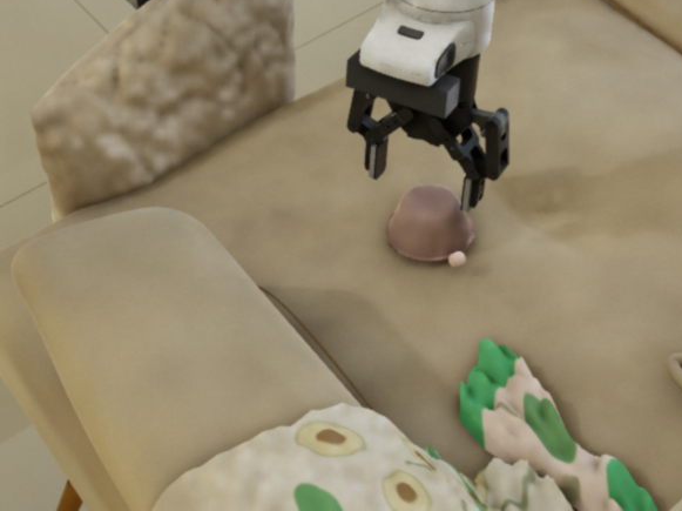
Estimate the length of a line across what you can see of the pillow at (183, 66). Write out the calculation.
Actual size ≈ 30.9 cm
Endpoints: (38, 150), (294, 3)
Size in pixels = √((294 − 38)² + (150 − 3)²) = 295 px
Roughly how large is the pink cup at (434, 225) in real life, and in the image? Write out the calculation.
Actual size ≈ 7.6 cm
Endpoints: (393, 211), (472, 238)
Size in pixels = √((472 − 393)² + (238 − 211)²) = 83 px
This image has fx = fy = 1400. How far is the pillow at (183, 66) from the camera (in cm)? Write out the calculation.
Distance from the camera = focal length × actual size / size in pixels = 1400 × 30.9 / 295 = 146.6 cm
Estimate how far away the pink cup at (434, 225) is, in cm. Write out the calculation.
Distance from the camera = focal length × actual size / size in pixels = 1400 × 7.6 / 83 = 128.2 cm
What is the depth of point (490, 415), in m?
1.11
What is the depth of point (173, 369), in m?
0.97
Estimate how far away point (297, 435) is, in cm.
92.0
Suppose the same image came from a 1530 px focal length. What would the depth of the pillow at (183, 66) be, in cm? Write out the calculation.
Distance from the camera = focal length × actual size / size in pixels = 1530 × 30.9 / 295 = 160.3 cm
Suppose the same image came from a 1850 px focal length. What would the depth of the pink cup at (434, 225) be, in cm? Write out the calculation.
Distance from the camera = focal length × actual size / size in pixels = 1850 × 7.6 / 83 = 169.4 cm
